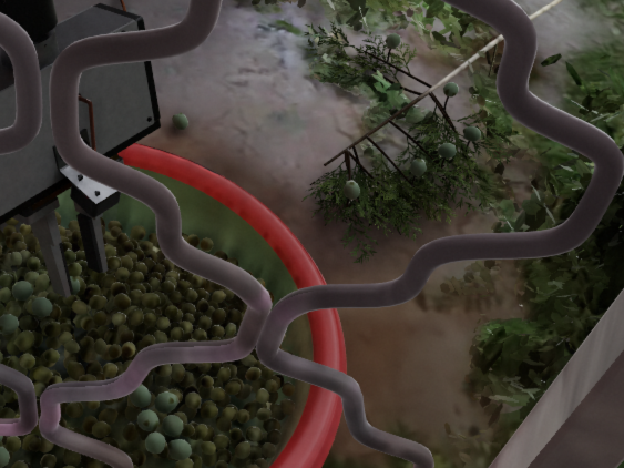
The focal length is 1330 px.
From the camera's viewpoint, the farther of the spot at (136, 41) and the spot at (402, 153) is the spot at (402, 153).
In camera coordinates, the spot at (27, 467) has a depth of eighty-seven centimetres.
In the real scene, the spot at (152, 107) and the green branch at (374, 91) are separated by forty-one centimetres, point to point.
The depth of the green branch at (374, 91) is one hundred twenty-six centimetres.
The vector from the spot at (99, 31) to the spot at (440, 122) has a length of forty-five centimetres.
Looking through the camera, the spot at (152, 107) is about eighty-eight centimetres away.
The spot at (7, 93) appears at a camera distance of seventy-eight centimetres.
